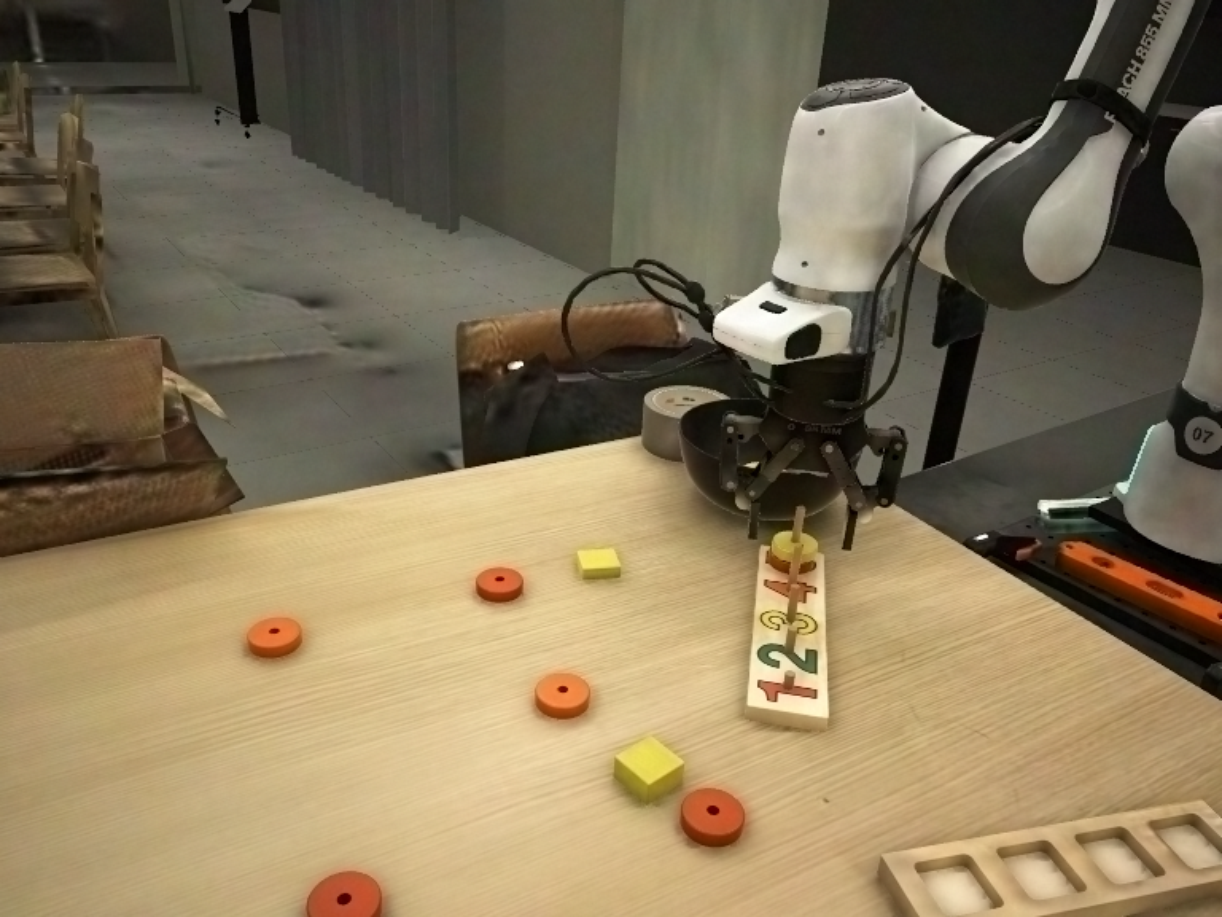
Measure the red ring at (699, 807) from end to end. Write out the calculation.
Physical span ≈ 3.7 cm
Endpoints: (679, 817), (744, 817)
Span in the image = 744 - 679 = 65 px
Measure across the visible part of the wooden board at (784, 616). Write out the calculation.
Physical span ≈ 5.4 cm
Endpoints: (754, 614), (825, 620)
Span in the image = sqrt((825 - 754)^2 + (620 - 614)^2) = 71 px
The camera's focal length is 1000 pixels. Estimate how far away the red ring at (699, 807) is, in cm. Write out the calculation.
Distance = focal length * physical span / span in the image = 1000 * 3.7 / 65 = 56.9 cm
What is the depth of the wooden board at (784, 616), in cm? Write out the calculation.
Distance = focal length * physical span / span in the image = 1000 * 5.4 / 71 = 76.1 cm
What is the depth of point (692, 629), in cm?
75.3
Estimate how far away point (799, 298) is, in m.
0.700
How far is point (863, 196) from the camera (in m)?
0.658
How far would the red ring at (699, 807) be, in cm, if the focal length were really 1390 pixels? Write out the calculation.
Distance = focal length * physical span / span in the image = 1390 * 3.7 / 65 = 79.1 cm
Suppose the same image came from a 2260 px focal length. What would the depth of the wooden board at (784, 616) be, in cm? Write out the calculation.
Distance = focal length * physical span / span in the image = 2260 * 5.4 / 71 = 171.9 cm
